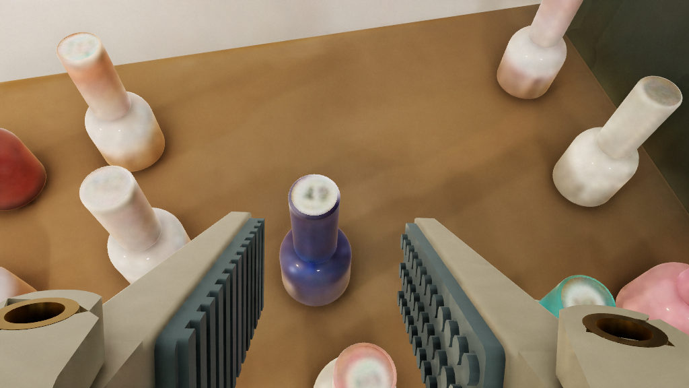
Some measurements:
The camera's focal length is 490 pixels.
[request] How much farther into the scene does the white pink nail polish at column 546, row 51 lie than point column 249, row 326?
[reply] Around 164 millimetres
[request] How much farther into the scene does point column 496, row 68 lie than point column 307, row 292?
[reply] Around 92 millimetres
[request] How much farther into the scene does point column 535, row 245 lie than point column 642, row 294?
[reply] Around 34 millimetres
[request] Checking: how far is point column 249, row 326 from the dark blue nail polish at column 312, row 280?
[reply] Around 102 millimetres
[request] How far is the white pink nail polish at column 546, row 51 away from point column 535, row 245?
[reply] Around 99 millimetres
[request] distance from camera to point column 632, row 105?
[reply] Around 192 millimetres
